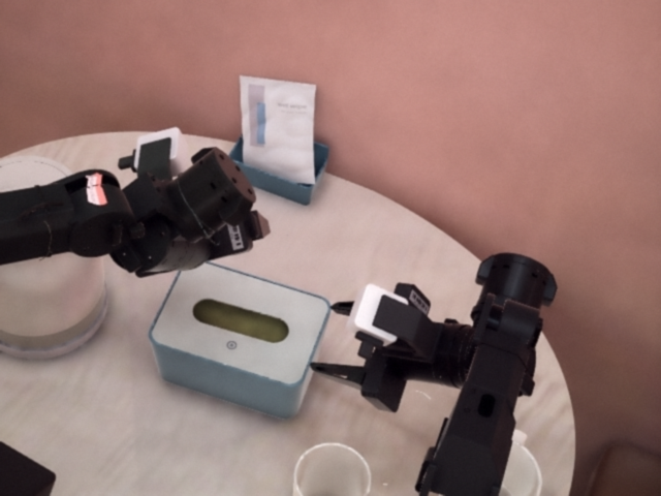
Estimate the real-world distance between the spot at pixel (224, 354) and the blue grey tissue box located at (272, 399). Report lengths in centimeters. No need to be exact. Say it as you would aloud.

Seven centimetres

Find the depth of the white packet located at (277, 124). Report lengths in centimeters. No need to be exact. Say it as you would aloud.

One hundred forty-nine centimetres

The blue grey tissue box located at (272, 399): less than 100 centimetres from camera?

No

